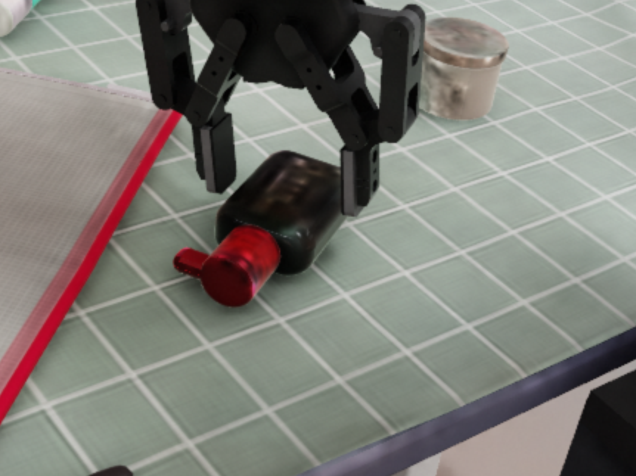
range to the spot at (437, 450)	52 cm
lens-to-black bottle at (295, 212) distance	57 cm
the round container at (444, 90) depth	72 cm
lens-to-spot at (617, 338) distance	57 cm
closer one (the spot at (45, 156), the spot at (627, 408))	the spot at (627, 408)
